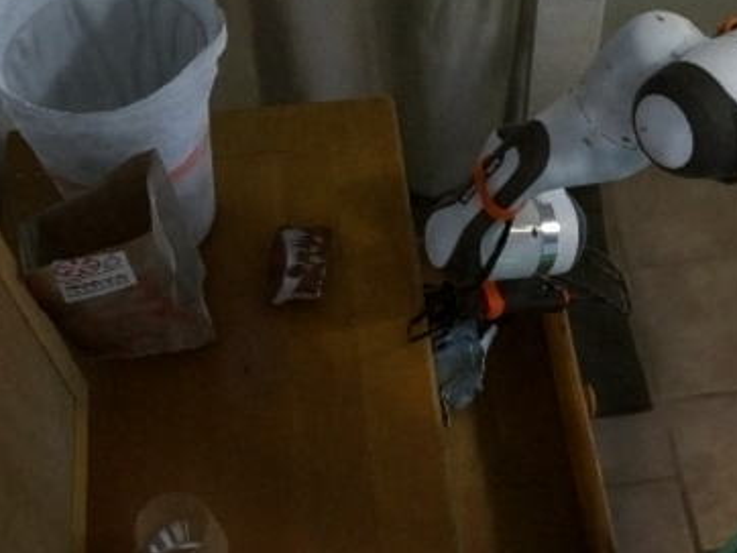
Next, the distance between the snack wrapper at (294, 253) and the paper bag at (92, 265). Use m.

0.31 m

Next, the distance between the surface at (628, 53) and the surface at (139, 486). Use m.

0.70 m

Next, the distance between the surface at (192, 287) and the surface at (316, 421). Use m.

0.20 m

